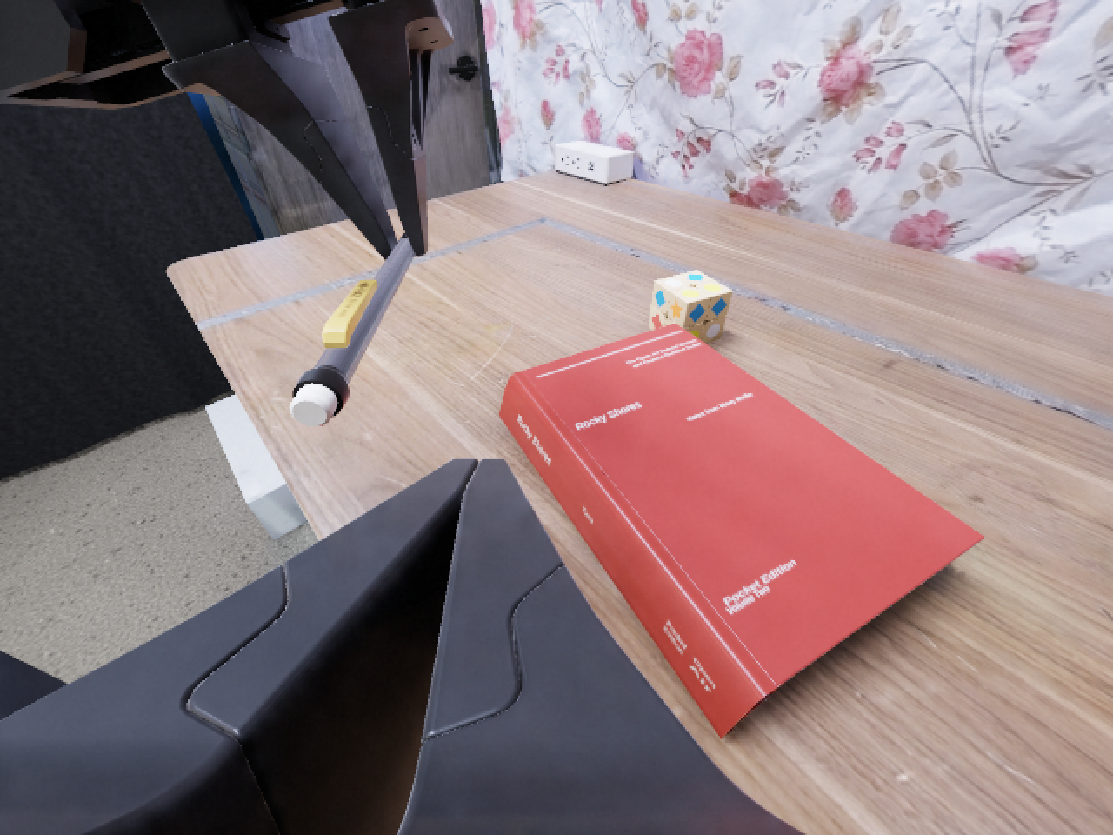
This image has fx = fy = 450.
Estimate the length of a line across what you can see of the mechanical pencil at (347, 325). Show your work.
Physical size: about 1.2 cm
Edge pixels: (330, 317), (371, 337)
Size in pixels = sqrt((371 - 330)^2 + (337 - 317)^2) = 46 px
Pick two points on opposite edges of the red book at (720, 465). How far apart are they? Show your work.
Physical size: about 23.2 cm
Edge pixels: (624, 339), (850, 634)
Size in pixels = sqrt((850 - 624)^2 + (634 - 339)^2) = 372 px
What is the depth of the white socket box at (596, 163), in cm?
88.3
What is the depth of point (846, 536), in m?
0.223
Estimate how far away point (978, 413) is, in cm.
34.5
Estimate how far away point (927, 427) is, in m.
0.334
